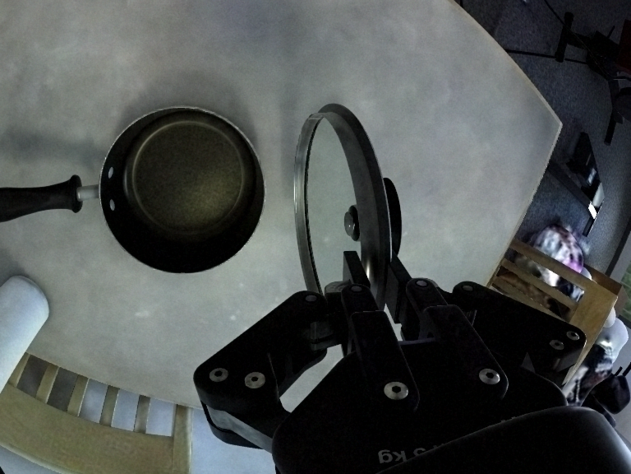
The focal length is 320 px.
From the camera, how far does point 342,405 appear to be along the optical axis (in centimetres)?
7.2

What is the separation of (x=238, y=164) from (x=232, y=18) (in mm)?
172

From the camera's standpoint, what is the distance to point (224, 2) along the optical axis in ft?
0.93

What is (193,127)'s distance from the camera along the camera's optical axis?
1.066ft

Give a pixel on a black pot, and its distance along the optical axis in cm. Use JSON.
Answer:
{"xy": [189, 184], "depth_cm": 34.6}

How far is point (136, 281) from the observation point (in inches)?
14.61

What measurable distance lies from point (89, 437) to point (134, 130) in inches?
18.31

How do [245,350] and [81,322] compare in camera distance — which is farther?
[81,322]

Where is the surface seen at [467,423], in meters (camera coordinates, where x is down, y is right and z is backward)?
(0.045, 0.037, -0.063)

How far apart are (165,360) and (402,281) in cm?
42.5

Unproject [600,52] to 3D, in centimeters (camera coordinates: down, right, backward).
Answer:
(-98.0, 151.3, -102.6)

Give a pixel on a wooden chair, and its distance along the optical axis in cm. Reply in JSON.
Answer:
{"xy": [588, 319], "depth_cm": 61.9}

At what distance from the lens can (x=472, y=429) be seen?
0.199 ft

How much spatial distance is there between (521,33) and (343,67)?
60.60 inches

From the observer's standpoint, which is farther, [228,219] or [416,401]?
[228,219]

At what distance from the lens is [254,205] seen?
34.7cm

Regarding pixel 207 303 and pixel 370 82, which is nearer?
pixel 370 82

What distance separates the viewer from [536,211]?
5.240 feet

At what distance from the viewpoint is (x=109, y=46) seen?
10.40 inches
